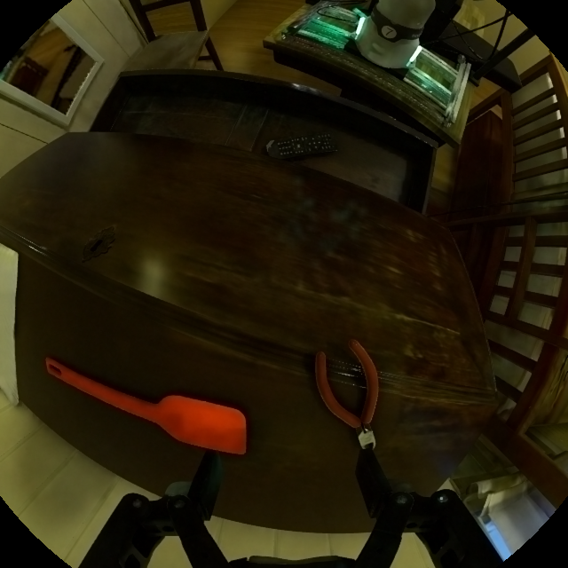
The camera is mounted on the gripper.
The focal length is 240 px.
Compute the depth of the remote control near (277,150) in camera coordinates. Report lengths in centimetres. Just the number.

49.6

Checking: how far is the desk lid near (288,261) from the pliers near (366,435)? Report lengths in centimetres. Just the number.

18.6

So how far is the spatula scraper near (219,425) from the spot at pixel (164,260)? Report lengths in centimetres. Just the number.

16.0

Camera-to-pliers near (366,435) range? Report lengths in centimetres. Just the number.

18.5

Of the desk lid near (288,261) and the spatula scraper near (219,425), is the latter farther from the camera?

nope

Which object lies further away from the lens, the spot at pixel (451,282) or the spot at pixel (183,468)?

spot at pixel (451,282)

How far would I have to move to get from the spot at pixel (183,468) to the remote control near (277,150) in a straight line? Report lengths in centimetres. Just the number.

59.6

